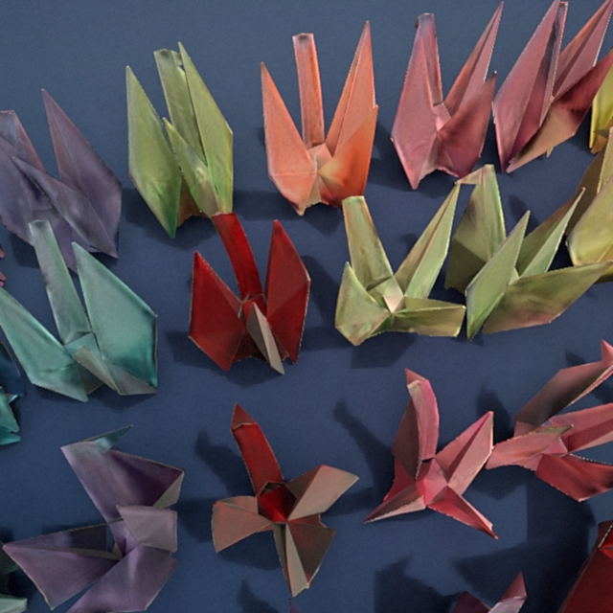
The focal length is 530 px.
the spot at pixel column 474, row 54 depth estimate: 0.179 m
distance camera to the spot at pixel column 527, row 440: 0.132 m
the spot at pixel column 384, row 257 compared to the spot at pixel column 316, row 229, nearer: The spot at pixel column 384, row 257
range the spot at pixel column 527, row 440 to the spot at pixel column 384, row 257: 0.068 m
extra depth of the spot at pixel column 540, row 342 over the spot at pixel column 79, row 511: 0.032 m
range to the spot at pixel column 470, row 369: 0.192 m
